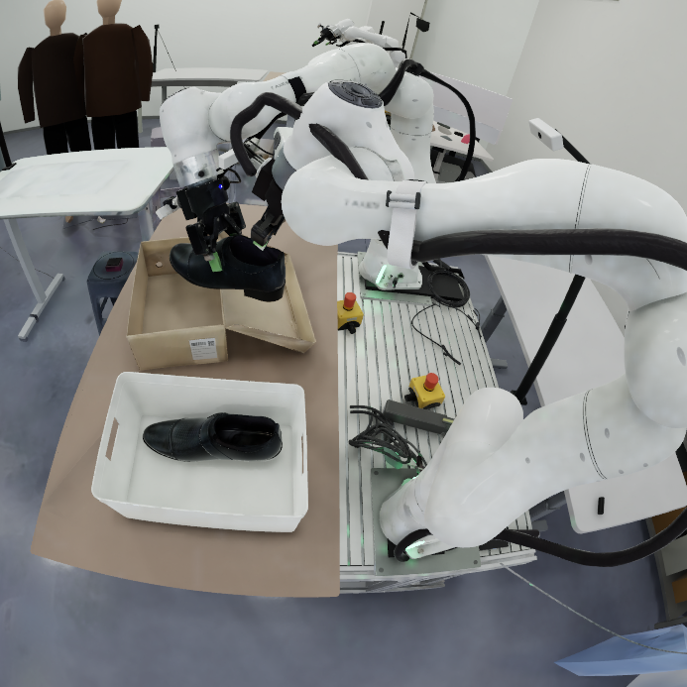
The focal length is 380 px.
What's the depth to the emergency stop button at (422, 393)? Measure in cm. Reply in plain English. Along the camera's viewing axis, the emergency stop button at (422, 393) is 94.8cm out.
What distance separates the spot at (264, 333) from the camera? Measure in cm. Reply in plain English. Judging by eye, the spot at (264, 333) is 77.6cm from the camera.
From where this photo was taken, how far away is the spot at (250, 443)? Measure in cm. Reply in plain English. The distance between the lens and the spot at (250, 443) is 66.9cm.
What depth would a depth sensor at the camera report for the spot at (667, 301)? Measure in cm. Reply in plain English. From where the picture was taken, the spot at (667, 301) is about 23.1cm away.
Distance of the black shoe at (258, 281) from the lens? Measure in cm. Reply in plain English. The distance between the lens and the black shoe at (258, 281) is 68.4cm.
